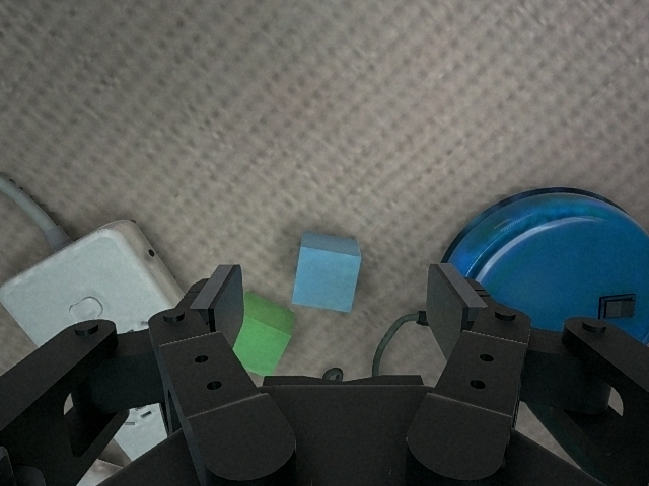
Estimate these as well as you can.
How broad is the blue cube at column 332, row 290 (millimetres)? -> 35 mm
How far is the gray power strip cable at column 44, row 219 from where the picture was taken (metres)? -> 0.268 m
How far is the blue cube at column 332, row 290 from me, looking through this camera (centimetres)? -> 25.6 cm
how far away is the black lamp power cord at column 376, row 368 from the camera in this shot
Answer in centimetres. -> 28.9 cm
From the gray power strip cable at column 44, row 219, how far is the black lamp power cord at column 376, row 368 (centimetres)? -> 22.7 cm
